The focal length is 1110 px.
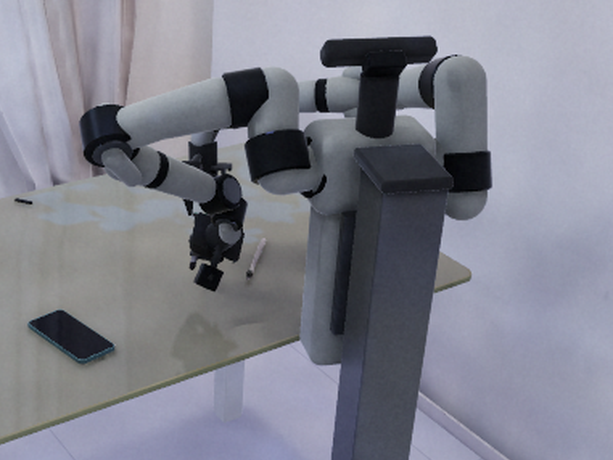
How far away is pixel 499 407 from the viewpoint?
287.5cm

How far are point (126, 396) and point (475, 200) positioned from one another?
0.66 meters

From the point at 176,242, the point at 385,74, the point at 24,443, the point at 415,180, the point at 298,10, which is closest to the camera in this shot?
the point at 415,180

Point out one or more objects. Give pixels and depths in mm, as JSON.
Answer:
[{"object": "black phone", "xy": [50, 327], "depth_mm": 1998}]

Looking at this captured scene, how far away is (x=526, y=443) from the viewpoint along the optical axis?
282.2 cm

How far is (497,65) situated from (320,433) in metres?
1.09

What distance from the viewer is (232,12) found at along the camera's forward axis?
3457mm

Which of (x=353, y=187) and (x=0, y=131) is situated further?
(x=0, y=131)

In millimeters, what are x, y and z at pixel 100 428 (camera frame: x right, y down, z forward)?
(-554, 535, 2948)

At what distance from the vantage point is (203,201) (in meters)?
1.90

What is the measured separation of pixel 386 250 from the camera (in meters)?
1.62

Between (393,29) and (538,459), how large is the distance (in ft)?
3.78

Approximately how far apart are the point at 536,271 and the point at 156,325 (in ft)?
3.38

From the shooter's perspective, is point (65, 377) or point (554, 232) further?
point (554, 232)

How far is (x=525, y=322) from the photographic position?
2.73 metres

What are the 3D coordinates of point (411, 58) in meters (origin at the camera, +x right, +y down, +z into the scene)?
(0.158, -0.259, 1.691)

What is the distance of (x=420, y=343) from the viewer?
5.637ft

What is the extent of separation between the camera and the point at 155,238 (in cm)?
234.7
